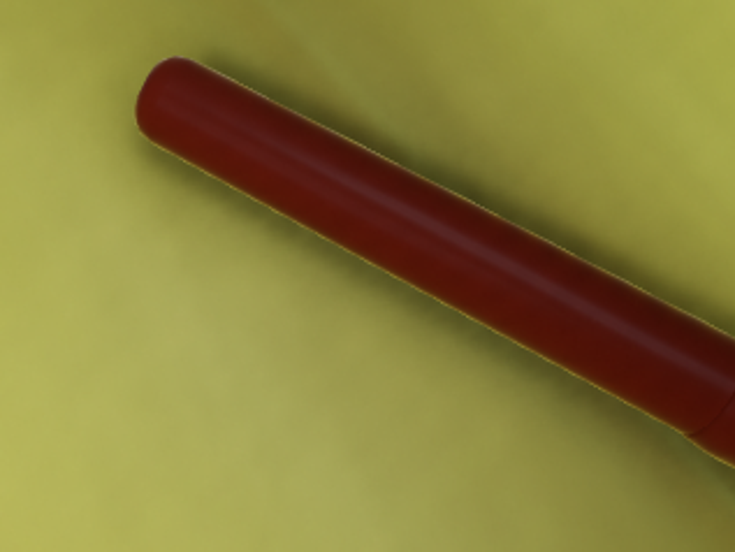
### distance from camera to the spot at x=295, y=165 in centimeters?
Its depth is about 10.2 cm.

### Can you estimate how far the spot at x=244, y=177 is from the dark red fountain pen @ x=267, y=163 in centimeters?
About 0.4 cm, straight-line.

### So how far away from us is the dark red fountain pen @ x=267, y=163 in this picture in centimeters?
10.2 cm, roughly.

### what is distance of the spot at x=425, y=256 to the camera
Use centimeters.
The camera is 10.2 cm from the spot at x=425, y=256.

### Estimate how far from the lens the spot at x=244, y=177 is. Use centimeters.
The camera is 10.4 cm from the spot at x=244, y=177.

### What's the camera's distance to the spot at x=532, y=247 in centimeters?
Depth: 10.3 cm.

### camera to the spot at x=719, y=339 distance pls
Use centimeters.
Maybe 10.4 cm.

